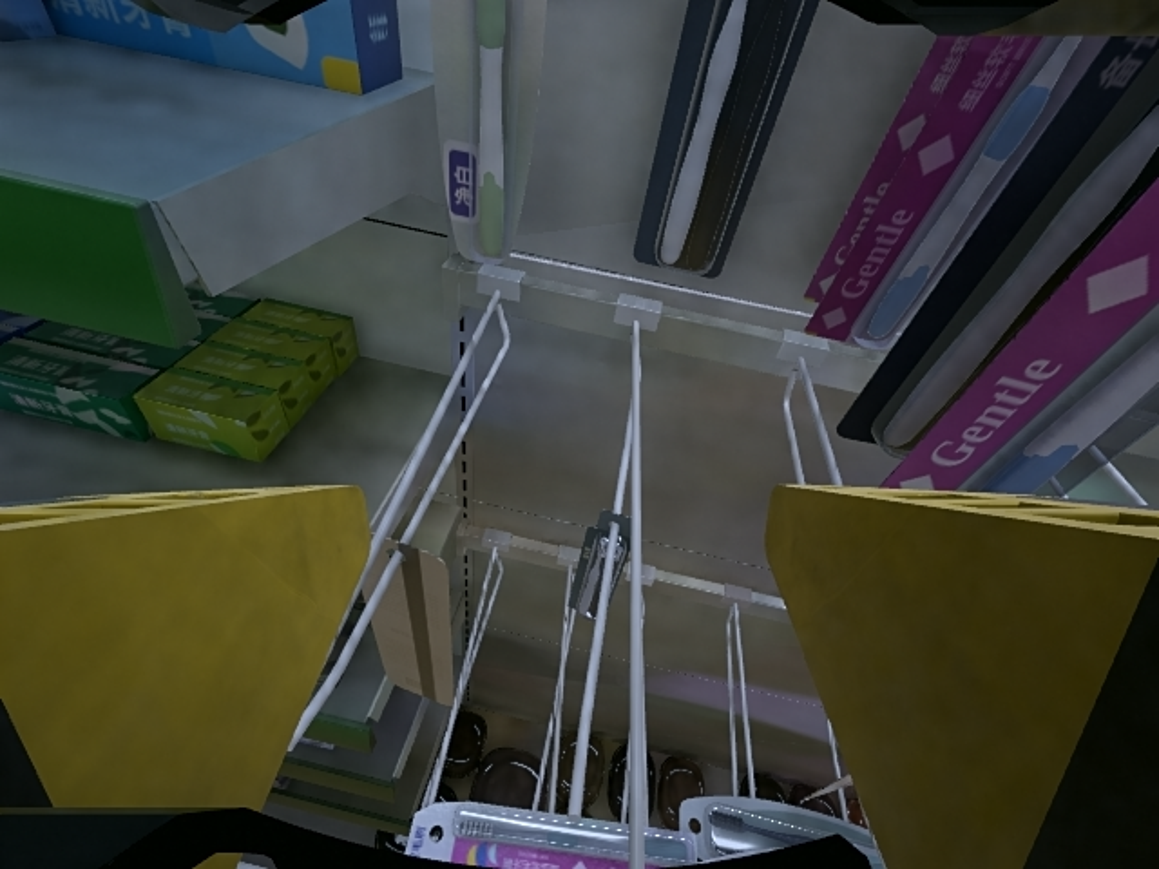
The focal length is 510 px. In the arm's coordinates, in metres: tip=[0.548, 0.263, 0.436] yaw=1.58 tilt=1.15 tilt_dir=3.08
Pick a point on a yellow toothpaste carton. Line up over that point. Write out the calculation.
Yellow toothpaste carton: at (174, 393)
Where the gripper would land: (496, 857)
Gap right in the image ≈ -0.248 m
Gap up in the image ≈ 0.209 m
Image right, in the arm's axes = (cos(yaw), sin(yaw)) = (cos(1.58), sin(1.58)) = (-0.009, 1.000)
Image up, in the arm's axes = (-sin(yaw), cos(yaw)) = (-1.000, -0.009)
Move = gap right * image right + gap up * image up = -0.248 * (-0.009, 1.000) + 0.209 * (-1.000, -0.009) = (-0.207, -0.250) m
Target = tip + move = (0.548, 0.263) + (-0.207, -0.250) = (0.341, 0.013) m
Length of the move = sqrt((-0.207)^2 + (-0.250)^2) = 0.325 m
Lined up before the move (within 0.02 m)? 0.325 >= 0.02, so no
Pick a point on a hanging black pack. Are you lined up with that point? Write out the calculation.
Hanging black pack: at (747, 82)
Where the gripper would land: (496, 857)
Gap right in the image ≈ 0.075 m
Gap up in the image ≈ 0.224 m
Image right, in the arm's axes = (cos(yaw), sin(yaw)) = (cos(1.58), sin(1.58)) = (-0.009, 1.000)
Image up, in the arm's axes = (-sin(yaw), cos(yaw)) = (-1.000, -0.009)
Move = gap right * image right + gap up * image up = 0.075 * (-0.009, 1.000) + 0.224 * (-1.000, -0.009) = (-0.225, 0.073) m
Target = tip + move = (0.548, 0.263) + (-0.225, 0.073) = (0.323, 0.336) m
Length of the move = sqrt((-0.225)^2 + 0.073^2) = 0.237 m
Lined up (within 0.02 m)? 0.237 >= 0.02, so no
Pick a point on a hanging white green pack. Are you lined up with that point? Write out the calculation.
Hanging white green pack: at (493, 151)
Where the gripper would land: (496, 857)
Gap right in the image ≈ -0.038 m
Gap up in the image ≈ 0.199 m
Image right, in the arm's axes = (cos(yaw), sin(yaw)) = (cos(1.58), sin(1.58)) = (-0.009, 1.000)
Image up, in the arm's axes = (-sin(yaw), cos(yaw)) = (-1.000, -0.009)
Move = gap right * image right + gap up * image up = -0.038 * (-0.009, 1.000) + 0.199 * (-1.000, -0.009) = (-0.199, -0.040) m
Target = tip + move = (0.548, 0.263) + (-0.199, -0.040) = (0.349, 0.223) m
Length of the move = sqrt((-0.199)^2 + (-0.040)^2) = 0.203 m
Lined up (within 0.02 m)? 0.203 >= 0.02, so no
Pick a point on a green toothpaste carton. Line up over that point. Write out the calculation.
Green toothpaste carton: at (57, 386)
Where the gripper would land: (496, 857)
Gap right in the image ≈ -0.318 m
Gap up in the image ≈ 0.205 m
Image right, in the arm's axes = (cos(yaw), sin(yaw)) = (cos(1.58), sin(1.58)) = (-0.009, 1.000)
Image up, in the arm's axes = (-sin(yaw), cos(yaw)) = (-1.000, -0.009)
Move = gap right * image right + gap up * image up = -0.318 * (-0.009, 1.000) + 0.205 * (-1.000, -0.009) = (-0.202, -0.320) m
Target = tip + move = (0.548, 0.263) + (-0.202, -0.320) = (0.346, -0.057) m
Length of the move = sqrt((-0.202)^2 + (-0.320)^2) = 0.378 m
Lined up before the move (within 0.02 m)? 0.378 >= 0.02, so no
